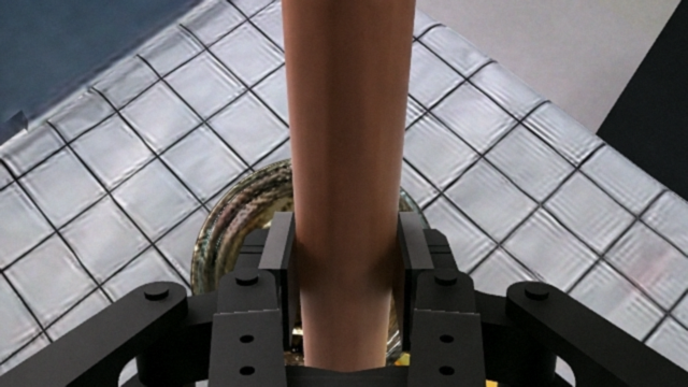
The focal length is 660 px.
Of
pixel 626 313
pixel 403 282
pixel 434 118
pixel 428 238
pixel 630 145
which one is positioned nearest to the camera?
pixel 403 282

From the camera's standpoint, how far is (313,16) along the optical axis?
0.390ft

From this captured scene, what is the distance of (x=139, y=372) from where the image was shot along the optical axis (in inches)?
5.50

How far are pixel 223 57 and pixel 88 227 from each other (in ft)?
0.487

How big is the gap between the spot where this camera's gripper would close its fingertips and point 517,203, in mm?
257

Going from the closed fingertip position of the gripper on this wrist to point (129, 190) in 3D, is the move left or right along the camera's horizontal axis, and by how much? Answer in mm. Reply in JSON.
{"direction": "left", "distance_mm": 136}

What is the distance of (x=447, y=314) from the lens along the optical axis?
0.121 m

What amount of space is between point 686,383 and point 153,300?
99 mm

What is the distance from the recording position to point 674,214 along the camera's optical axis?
16.16 inches

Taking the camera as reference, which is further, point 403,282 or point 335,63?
point 403,282

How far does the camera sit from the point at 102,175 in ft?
1.392

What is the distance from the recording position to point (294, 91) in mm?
135

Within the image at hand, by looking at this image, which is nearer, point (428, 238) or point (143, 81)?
point (428, 238)

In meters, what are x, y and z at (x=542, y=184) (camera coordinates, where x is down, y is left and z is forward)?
(-0.006, -0.126, 0.420)

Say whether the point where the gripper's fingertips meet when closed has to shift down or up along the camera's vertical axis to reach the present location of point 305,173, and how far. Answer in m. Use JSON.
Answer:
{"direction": "up", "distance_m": 0.021}

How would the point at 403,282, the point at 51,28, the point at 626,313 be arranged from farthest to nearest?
the point at 51,28, the point at 626,313, the point at 403,282

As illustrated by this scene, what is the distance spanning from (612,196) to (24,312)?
14.25 inches

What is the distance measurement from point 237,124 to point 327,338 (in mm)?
278

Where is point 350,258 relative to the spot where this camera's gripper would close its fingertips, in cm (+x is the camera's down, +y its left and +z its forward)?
(-0.1, -0.1, -2.1)

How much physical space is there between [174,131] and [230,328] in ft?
1.120

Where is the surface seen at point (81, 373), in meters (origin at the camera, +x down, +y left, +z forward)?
(0.031, 0.045, 0.112)

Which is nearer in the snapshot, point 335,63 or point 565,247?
point 335,63

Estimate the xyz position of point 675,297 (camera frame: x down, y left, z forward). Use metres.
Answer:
(0.061, -0.194, 0.387)

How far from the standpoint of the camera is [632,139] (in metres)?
0.711

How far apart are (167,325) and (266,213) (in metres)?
0.259

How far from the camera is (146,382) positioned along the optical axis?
0.139 meters

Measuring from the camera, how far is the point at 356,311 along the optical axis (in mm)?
176
